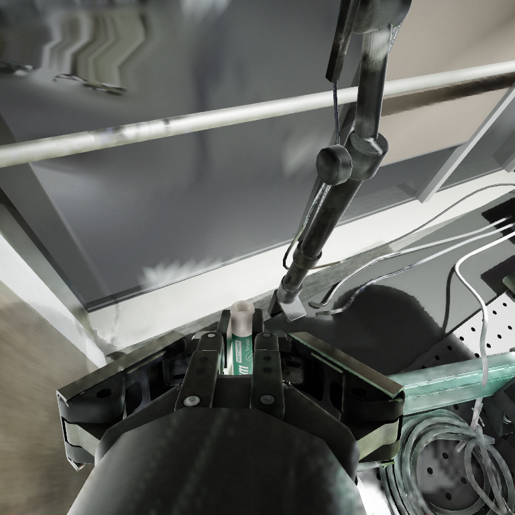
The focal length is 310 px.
Input: How far should you strafe to line up with the cable coil seen at (423, 434)? Spell it out.
Output: Right by one hundred eighty-eight millimetres.
Input: Need depth of the cable coil seen at (423, 434) from the camera. Spell it out.
Output: Three hundred thirty-eight millimetres.
